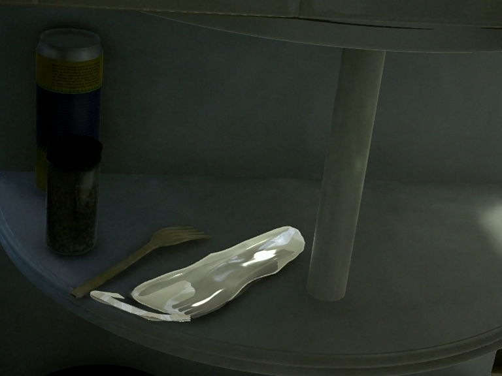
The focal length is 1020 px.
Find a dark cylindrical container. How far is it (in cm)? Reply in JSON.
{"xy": [66, 200], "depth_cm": 81.4}
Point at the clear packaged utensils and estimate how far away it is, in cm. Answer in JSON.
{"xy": [205, 287], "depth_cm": 78.7}
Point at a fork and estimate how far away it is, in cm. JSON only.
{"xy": [179, 232], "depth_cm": 87.0}
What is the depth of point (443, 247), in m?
0.918
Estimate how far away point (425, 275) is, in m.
0.869
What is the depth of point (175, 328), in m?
0.764
